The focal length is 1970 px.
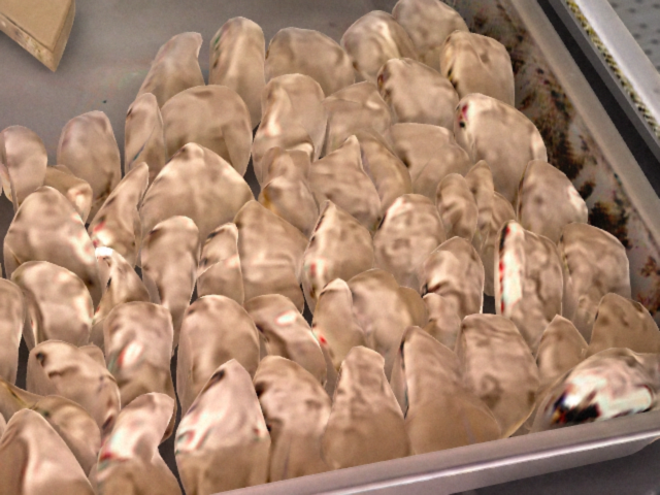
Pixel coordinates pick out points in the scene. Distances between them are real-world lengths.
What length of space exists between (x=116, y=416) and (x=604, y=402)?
17.9 cm

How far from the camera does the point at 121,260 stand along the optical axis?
2.608 feet

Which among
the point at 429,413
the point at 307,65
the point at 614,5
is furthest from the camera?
the point at 614,5

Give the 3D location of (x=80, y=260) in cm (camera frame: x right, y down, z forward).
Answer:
(-10.2, 0.5, 80.5)

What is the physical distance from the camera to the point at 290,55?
0.894m

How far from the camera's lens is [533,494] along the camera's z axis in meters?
0.751

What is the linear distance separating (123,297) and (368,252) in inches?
3.99

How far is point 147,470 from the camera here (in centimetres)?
71.7

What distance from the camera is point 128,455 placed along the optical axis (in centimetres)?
71.7

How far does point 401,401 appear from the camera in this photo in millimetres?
750

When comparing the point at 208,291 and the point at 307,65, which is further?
the point at 307,65

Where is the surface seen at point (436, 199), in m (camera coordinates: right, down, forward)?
(0.045, -0.020, 0.828)

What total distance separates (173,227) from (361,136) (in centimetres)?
10.3

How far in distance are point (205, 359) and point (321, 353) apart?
0.045m

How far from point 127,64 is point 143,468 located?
0.922 ft

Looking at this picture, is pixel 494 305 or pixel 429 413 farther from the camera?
pixel 494 305

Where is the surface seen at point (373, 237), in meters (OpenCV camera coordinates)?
(0.018, -0.004, 0.814)

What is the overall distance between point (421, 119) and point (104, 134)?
0.456 ft

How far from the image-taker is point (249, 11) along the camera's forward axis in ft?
3.192

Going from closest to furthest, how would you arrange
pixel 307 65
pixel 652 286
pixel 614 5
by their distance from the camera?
1. pixel 652 286
2. pixel 307 65
3. pixel 614 5

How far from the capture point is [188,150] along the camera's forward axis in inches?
32.54

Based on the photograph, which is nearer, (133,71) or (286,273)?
(286,273)

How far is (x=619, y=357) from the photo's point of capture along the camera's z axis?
72.4 cm
